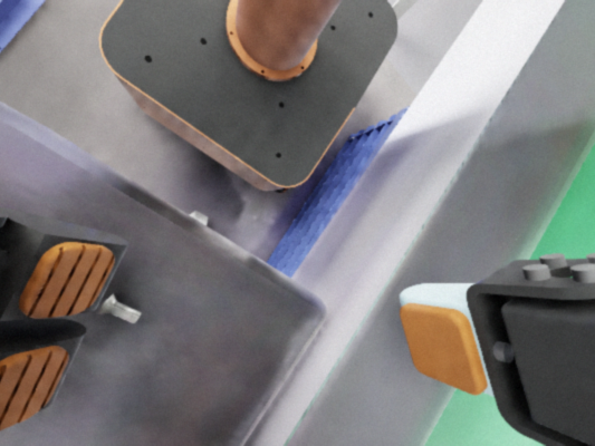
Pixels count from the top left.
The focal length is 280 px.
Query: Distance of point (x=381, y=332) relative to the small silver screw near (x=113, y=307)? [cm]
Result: They're about 9.3 centimetres apart.
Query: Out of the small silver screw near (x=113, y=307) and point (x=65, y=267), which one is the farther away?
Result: The small silver screw near (x=113, y=307) is more distant.
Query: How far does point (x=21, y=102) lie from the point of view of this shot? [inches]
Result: Around 27.4 inches.
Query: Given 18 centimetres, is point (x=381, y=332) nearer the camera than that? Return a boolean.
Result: True
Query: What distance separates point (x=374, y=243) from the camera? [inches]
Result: Approximately 5.3 inches.
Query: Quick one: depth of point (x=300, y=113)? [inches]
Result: 24.3 inches, roughly.
